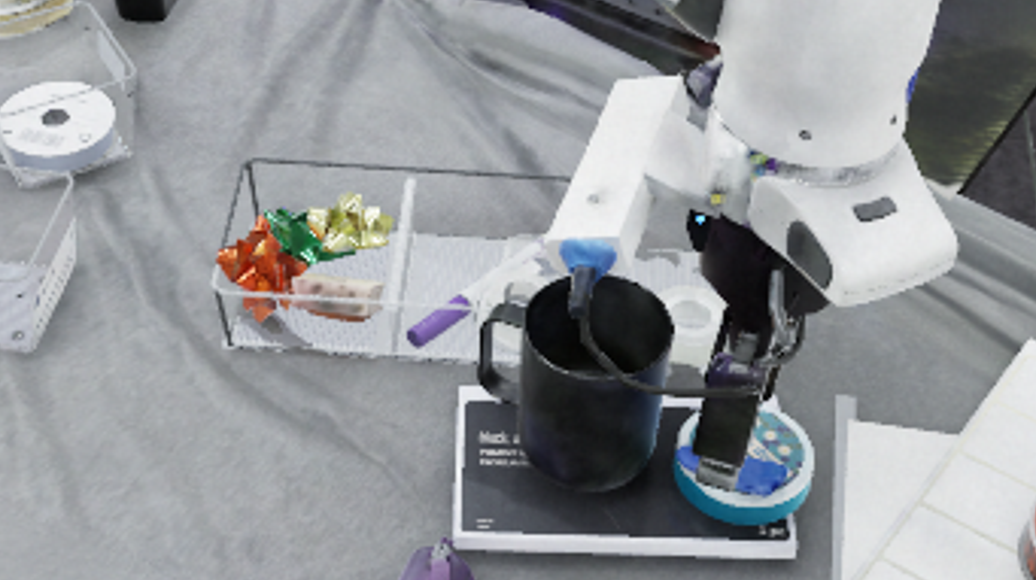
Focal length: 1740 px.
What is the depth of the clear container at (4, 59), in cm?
124.9
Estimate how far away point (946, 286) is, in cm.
114.8
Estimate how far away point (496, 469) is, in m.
1.008
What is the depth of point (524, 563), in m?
0.983
